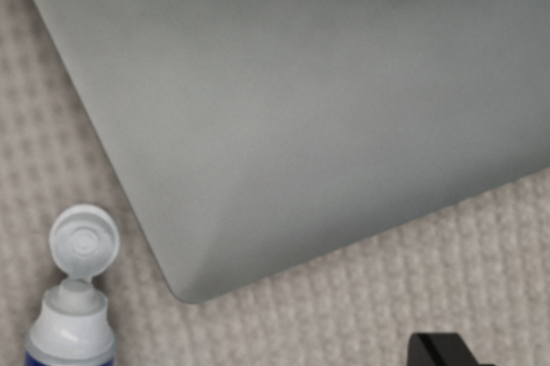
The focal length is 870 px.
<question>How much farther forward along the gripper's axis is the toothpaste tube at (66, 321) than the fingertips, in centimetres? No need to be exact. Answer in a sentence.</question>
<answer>The remaining forward travel before the fingers are even with the toothpaste tube at (66, 321) is 18 centimetres.</answer>
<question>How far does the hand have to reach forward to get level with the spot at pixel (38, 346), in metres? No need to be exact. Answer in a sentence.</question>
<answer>The along-axis distance from the fingertips to the spot at pixel (38, 346) works out to 0.18 metres.</answer>
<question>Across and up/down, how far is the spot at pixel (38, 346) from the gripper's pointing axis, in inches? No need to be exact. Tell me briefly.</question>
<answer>Shift 2 inches to the left and 4 inches down.</answer>
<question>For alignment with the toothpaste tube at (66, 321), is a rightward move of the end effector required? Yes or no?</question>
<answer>no</answer>
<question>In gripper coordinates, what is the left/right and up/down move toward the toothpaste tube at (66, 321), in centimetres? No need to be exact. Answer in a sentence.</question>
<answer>The gripper should go 3 centimetres to the left and 8 centimetres down.</answer>
